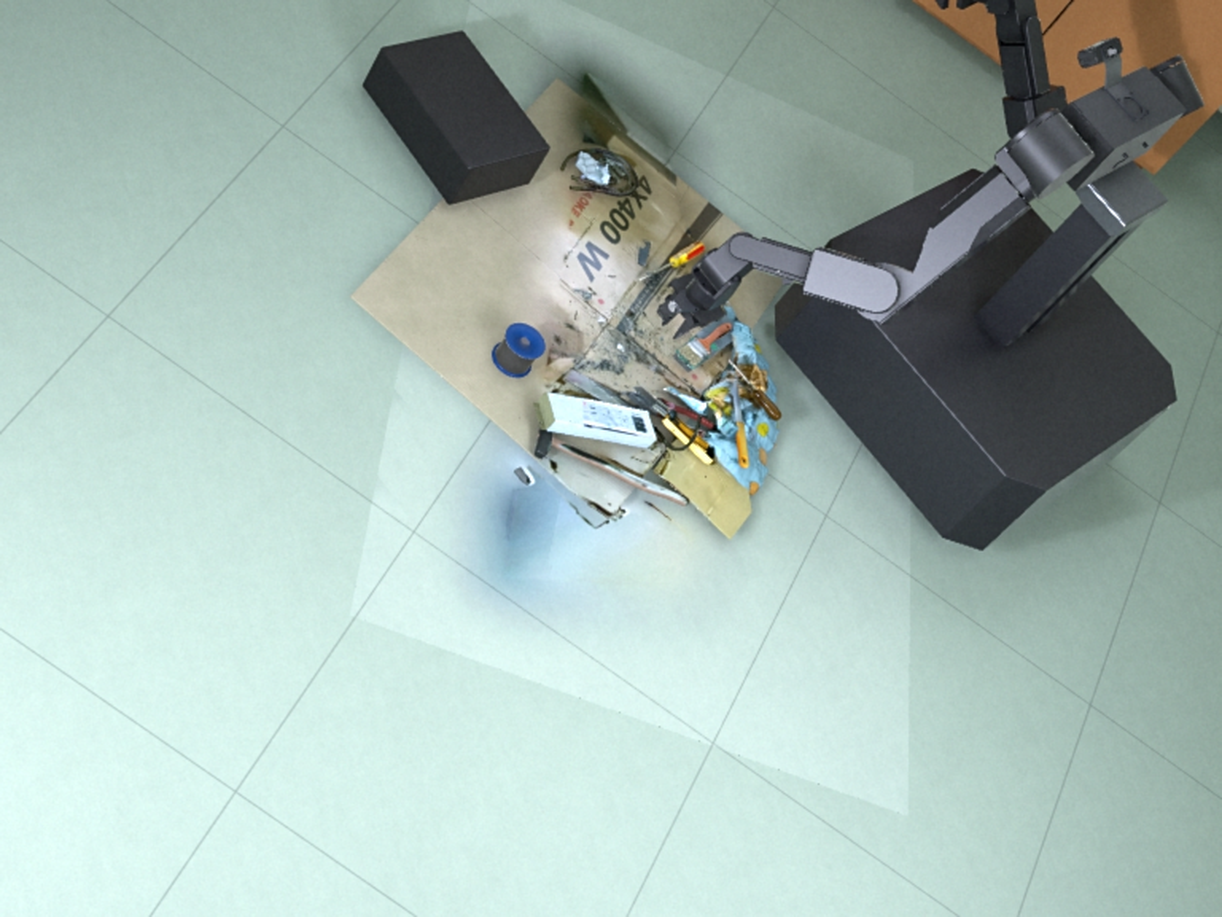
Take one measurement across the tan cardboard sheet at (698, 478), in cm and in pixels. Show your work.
Real span ~ 18.9 cm
Edges: (665, 449), (746, 519)
Apparent span = sqrt((746 - 665)**2 + (519 - 449)**2) = 107 px
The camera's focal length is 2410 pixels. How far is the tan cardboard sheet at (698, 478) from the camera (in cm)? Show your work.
Distance = focal length * real span / apparent span = 2410 * 18.9 / 107 = 425.7 cm
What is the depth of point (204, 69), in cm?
427.7
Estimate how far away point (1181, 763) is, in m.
4.43
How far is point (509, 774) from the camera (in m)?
3.72
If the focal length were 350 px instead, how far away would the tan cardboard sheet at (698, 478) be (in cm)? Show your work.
Distance = focal length * real span / apparent span = 350 * 18.9 / 107 = 61.8 cm
